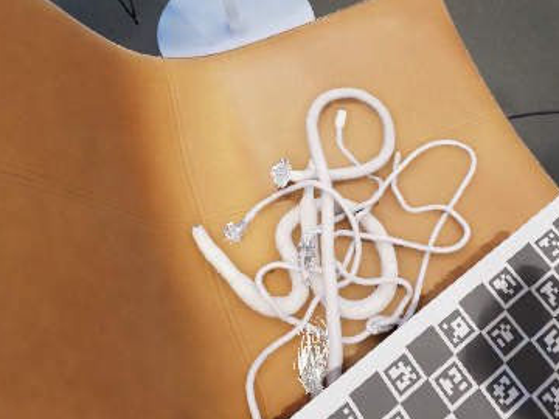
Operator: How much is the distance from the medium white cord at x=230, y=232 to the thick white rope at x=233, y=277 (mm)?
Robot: ~56 mm.
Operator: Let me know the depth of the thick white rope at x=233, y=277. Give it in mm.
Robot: ~371 mm.
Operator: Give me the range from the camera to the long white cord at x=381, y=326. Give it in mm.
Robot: ~344 mm.
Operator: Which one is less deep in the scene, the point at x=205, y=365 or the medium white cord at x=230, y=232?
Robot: The point at x=205, y=365.
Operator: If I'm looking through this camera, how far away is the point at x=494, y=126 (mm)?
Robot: ~400 mm.
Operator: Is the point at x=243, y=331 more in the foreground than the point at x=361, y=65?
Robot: Yes.
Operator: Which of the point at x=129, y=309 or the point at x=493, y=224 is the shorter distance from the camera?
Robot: The point at x=129, y=309.
